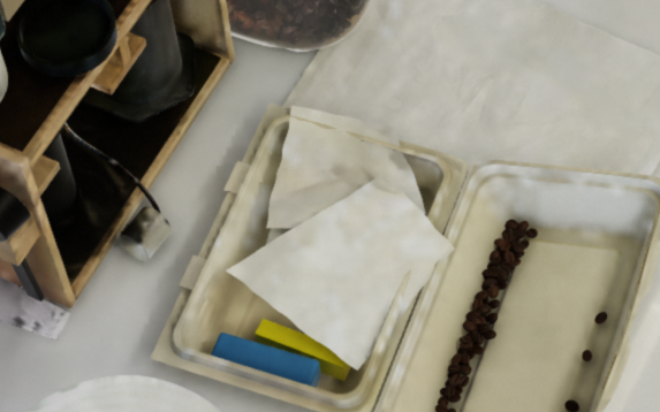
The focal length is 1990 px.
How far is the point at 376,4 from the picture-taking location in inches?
64.15

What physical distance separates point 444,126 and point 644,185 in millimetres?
190

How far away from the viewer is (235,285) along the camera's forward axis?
149.9 cm

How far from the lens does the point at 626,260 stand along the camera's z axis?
4.792ft

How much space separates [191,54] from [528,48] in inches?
10.64

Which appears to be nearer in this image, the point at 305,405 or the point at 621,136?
the point at 305,405

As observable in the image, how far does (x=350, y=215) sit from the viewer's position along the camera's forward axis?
1.463 m

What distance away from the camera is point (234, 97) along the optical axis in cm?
159.1

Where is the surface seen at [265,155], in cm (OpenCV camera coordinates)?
(-4.9, -3.8, 151.8)

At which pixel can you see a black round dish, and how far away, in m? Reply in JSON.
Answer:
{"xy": [54, 36], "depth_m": 1.379}

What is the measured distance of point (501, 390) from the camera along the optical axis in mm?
1427

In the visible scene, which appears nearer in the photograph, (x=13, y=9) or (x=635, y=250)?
(x=13, y=9)

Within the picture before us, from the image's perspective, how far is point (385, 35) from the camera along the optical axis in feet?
5.286

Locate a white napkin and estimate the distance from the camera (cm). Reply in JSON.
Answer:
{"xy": [324, 257], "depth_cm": 144.6}

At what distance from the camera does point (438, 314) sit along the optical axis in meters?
1.448

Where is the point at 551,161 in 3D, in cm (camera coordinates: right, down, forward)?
(17.2, -3.4, 154.1)

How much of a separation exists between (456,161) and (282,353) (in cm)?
20.4

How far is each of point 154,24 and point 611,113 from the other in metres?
0.366

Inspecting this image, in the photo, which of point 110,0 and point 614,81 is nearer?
point 110,0
